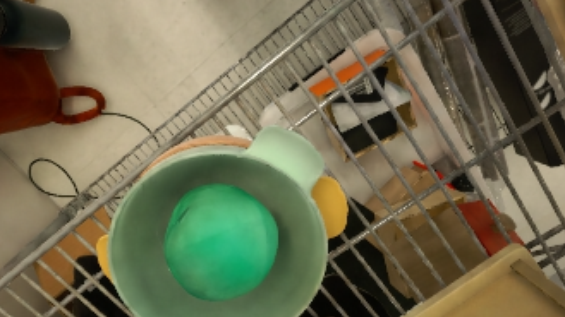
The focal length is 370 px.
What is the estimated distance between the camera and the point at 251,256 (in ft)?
0.62

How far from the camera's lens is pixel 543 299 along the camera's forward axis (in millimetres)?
272

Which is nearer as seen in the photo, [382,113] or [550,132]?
[550,132]

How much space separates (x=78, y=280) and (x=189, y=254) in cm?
59.3

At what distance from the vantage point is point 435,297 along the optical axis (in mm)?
311

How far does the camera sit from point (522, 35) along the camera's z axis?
755 mm

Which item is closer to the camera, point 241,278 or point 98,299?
point 241,278

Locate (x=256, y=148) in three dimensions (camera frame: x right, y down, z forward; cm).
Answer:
(-1.4, -0.5, 18.5)

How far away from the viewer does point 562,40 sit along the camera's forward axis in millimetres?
264

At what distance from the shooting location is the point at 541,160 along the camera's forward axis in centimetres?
84.6

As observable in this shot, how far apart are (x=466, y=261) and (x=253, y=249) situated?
0.39 m

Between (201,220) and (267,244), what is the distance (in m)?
0.04

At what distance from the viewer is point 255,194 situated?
0.24m

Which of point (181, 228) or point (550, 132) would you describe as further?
point (550, 132)

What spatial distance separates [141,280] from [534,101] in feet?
0.94

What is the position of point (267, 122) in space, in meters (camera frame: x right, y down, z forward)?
(-0.032, -0.062, 0.676)

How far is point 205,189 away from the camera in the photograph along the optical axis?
0.21 metres

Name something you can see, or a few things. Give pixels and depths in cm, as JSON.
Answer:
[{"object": "flask", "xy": [9, 23], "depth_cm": 63.8}]
